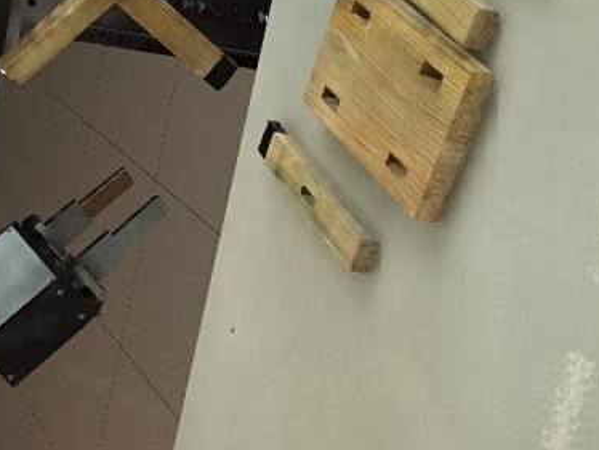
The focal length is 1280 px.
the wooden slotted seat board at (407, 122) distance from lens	105.5 centimeters.
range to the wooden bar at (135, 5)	97.7 centimeters.
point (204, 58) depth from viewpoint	101.3 centimeters.
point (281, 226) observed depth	128.7 centimeters.
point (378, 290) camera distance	112.1 centimeters.
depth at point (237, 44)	173.2 centimeters.
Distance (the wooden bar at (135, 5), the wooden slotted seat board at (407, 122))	24.4 centimeters.
